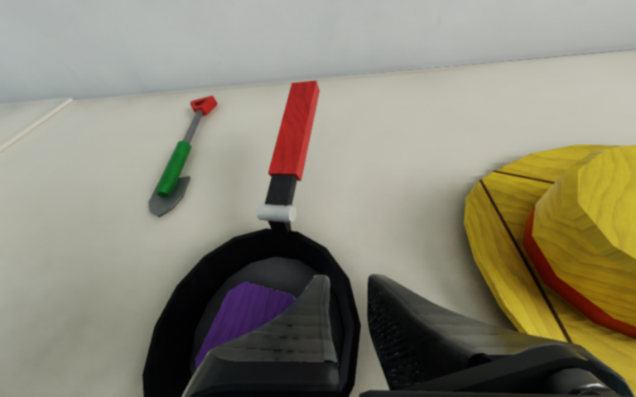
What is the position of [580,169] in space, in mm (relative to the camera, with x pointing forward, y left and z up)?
(98, -109, 12)

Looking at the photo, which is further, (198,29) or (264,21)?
(198,29)

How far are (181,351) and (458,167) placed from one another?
20.1cm

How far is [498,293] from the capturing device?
0.101 meters

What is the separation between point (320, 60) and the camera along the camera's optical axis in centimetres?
26.7

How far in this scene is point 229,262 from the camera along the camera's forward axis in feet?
0.474

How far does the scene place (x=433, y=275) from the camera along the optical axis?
0.411ft

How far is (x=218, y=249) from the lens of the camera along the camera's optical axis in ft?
0.455

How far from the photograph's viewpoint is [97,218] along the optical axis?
0.711ft

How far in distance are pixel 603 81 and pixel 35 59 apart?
72.4cm

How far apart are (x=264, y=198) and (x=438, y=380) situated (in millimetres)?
168

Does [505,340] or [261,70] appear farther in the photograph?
[261,70]

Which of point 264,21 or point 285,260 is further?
point 264,21

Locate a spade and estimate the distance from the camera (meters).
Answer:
(175,186), 0.214 meters

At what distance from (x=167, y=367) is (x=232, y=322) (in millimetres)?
40

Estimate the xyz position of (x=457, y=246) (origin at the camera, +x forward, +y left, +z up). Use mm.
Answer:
(132, -78, -27)

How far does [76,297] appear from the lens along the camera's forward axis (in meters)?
0.169

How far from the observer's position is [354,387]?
0.105 meters
